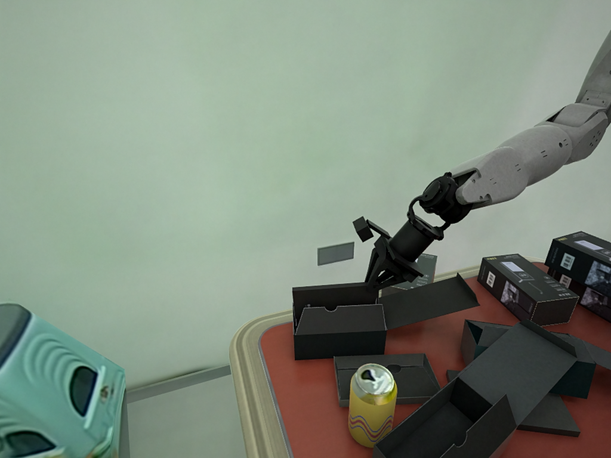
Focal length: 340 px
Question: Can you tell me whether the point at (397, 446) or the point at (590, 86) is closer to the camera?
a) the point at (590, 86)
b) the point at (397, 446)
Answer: b) the point at (397, 446)

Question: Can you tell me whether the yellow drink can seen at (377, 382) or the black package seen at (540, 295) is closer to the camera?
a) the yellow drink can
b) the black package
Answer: a) the yellow drink can

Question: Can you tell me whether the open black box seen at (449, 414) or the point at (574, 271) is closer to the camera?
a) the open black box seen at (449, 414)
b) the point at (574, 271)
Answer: a) the open black box seen at (449, 414)

